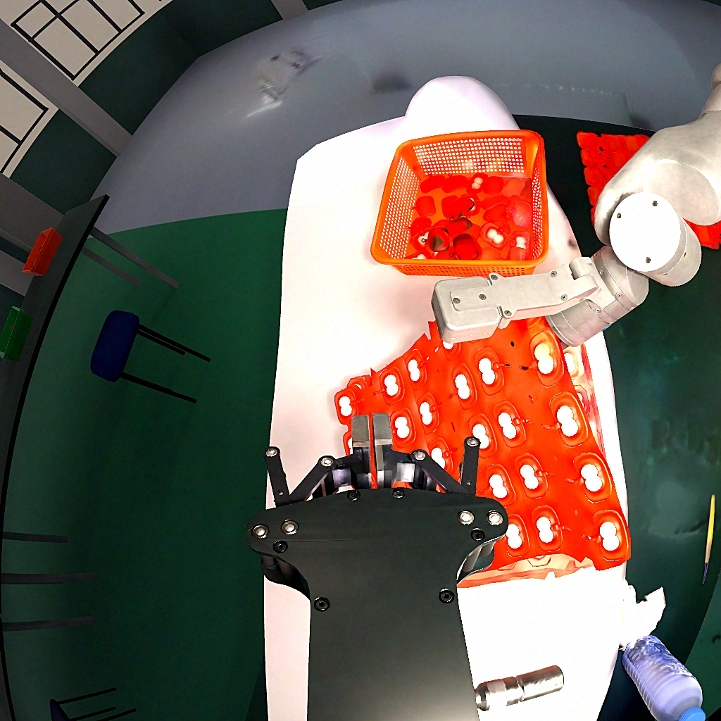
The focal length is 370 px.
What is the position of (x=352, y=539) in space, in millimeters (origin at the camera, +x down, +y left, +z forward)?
(58, 3, 112)

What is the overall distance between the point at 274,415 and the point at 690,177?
0.668 metres

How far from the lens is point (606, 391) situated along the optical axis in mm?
458

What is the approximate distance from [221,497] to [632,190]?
1.794 m

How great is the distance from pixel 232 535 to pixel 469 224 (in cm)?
157.2

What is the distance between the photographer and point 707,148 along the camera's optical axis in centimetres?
17.3

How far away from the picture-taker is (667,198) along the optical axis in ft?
0.748

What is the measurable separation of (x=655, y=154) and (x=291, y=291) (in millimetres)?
644

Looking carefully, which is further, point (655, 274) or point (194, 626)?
point (194, 626)

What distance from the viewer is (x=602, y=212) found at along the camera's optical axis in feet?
0.769

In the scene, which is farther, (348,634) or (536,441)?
(536,441)

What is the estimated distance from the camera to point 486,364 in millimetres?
368

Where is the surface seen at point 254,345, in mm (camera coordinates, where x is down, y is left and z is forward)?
(-74, 519, 1782)

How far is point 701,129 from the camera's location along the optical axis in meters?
0.181

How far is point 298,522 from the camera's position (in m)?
0.118

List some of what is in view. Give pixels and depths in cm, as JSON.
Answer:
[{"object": "orange basket", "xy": [406, 151], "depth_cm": 63.9}, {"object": "white crumpled tissue", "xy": [637, 620], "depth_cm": 32.8}, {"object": "water bottle", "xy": [650, 662], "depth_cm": 25.5}]

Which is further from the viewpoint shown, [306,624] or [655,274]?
[306,624]

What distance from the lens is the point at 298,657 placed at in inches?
19.27
